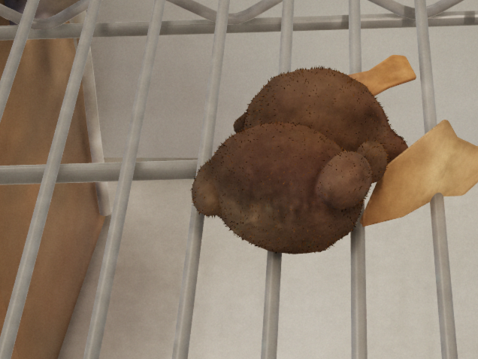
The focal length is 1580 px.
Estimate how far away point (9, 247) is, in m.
1.289
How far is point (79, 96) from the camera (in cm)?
150.0
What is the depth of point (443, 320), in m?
0.355
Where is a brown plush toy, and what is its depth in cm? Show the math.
Position in the image: (258, 175)
Edge pixels: (306, 69), (368, 225)
Span in the image = sqrt((368 - 306)^2 + (225 - 69)^2) = 168 px
True span ≈ 4.2 cm
Depth = focal length * true span / span in the image = 1580 * 4.2 / 168 = 39.5 cm
